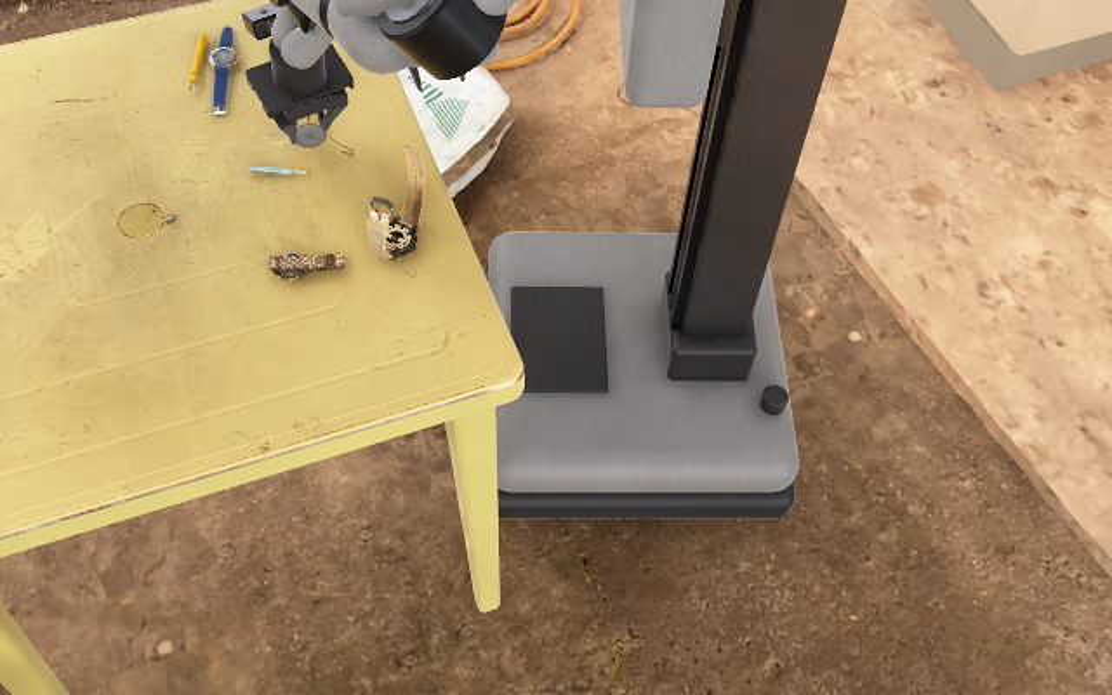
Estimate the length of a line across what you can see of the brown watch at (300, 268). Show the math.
Physical size ≈ 7.9 cm
Edge pixels: (269, 268), (343, 268)
Size in the image = 343 - 269 = 74 px
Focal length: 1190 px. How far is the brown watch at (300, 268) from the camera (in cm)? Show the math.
Distance from the camera = focal length * physical size / size in the image = 1190 * 7.9 / 74 = 127.0 cm
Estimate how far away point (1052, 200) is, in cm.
226.3
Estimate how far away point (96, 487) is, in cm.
114.9
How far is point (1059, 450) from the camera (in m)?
1.961
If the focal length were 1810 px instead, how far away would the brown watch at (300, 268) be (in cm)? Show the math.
Distance from the camera = focal length * physical size / size in the image = 1810 * 7.9 / 74 = 193.2 cm
